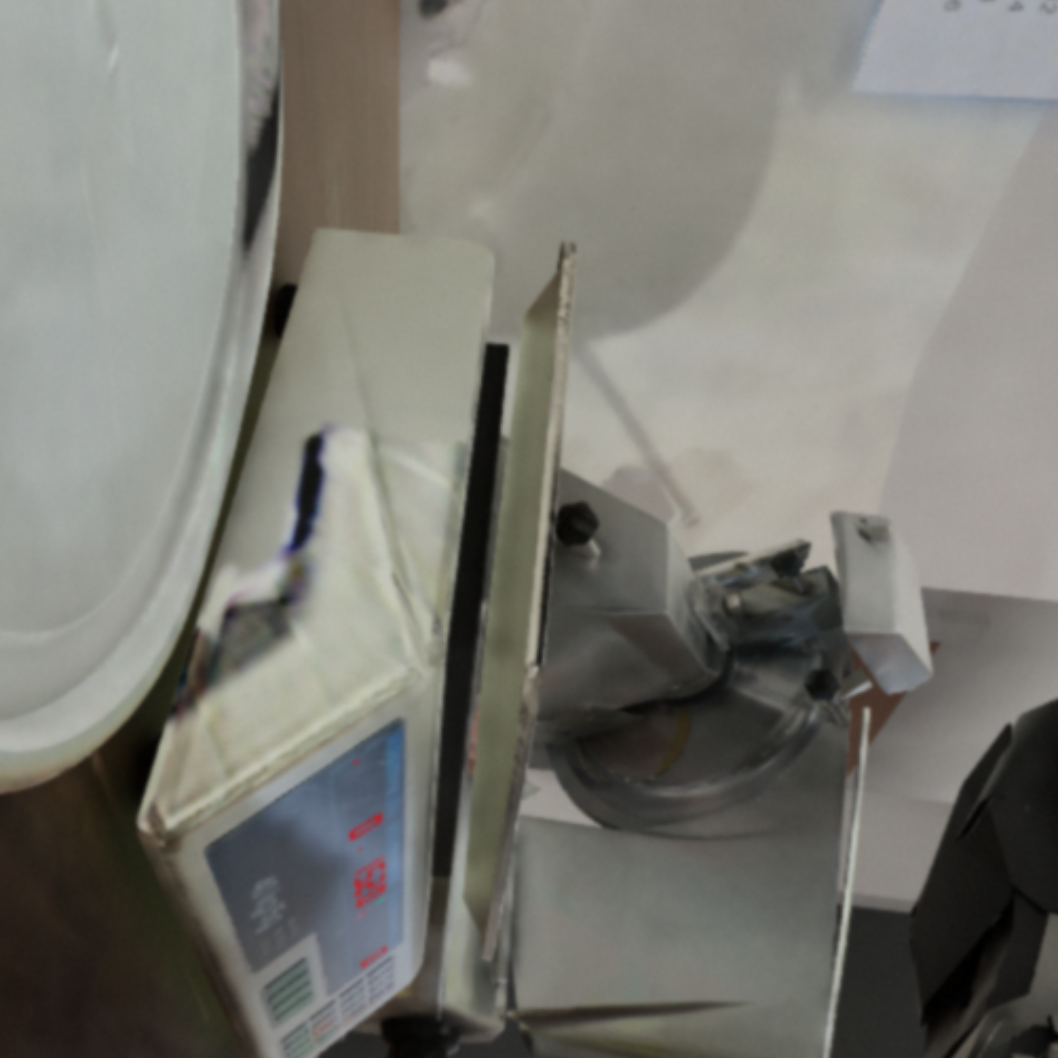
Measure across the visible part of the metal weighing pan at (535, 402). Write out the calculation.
Real size ≈ 34.5 cm
Edge pixels: (483, 958), (551, 279)
Apparent size = √((551 - 483)² + (958 - 279)²) = 682 px
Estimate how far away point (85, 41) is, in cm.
25.5
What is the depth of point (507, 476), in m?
0.46
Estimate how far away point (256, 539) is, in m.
0.40
